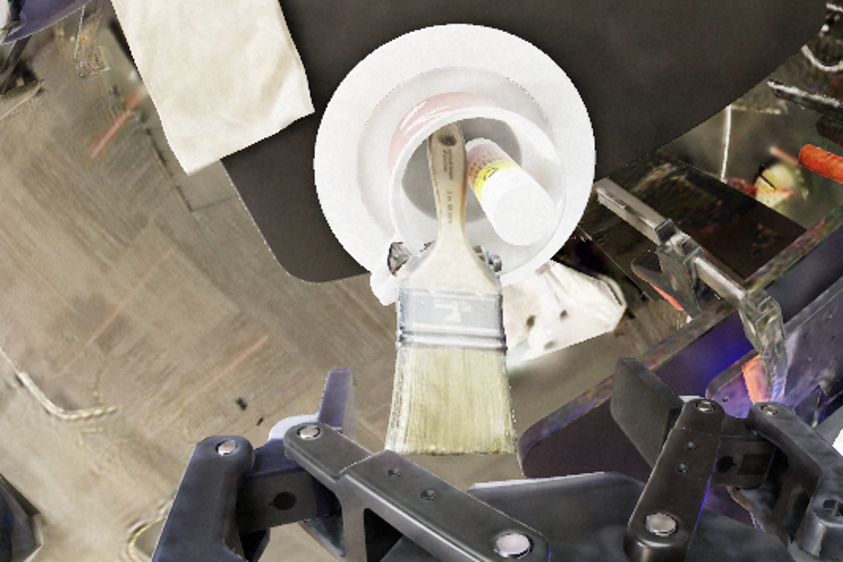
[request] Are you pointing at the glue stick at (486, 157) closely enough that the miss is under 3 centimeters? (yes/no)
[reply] No
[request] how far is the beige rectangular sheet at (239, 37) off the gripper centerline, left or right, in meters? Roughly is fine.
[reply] Left: 0.13 meters
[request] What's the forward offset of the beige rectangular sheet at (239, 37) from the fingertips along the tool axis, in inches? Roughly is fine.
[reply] 7 inches
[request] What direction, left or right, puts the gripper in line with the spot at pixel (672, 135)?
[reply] Right
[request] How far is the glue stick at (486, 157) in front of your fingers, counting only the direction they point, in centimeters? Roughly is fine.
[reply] 13 centimeters
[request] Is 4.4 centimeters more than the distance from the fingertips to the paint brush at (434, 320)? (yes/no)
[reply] No
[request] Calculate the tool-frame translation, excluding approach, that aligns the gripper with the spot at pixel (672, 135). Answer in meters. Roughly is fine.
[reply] Right: 0.18 meters, up: 0.10 meters
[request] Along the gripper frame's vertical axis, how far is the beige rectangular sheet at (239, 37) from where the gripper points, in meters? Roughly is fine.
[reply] Up: 0.16 meters
